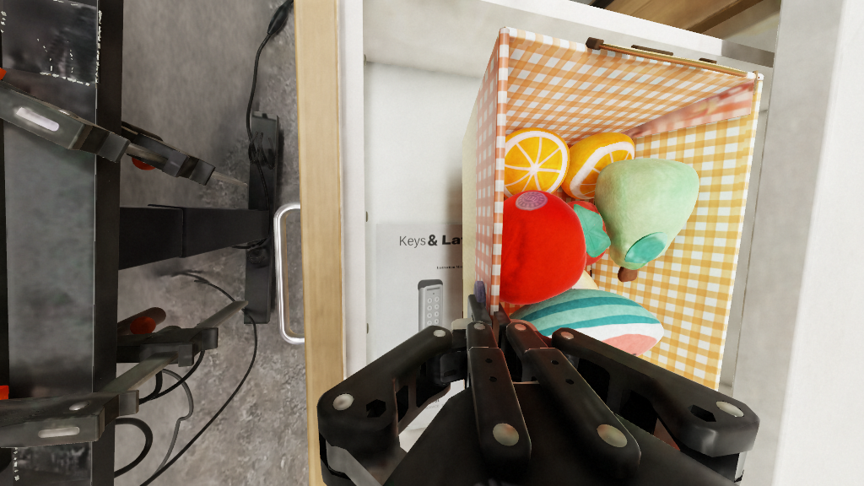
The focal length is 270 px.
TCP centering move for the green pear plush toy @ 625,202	Right: 9.9 centimeters, then up: 6.3 centimeters.
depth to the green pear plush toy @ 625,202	18.2 centimeters.
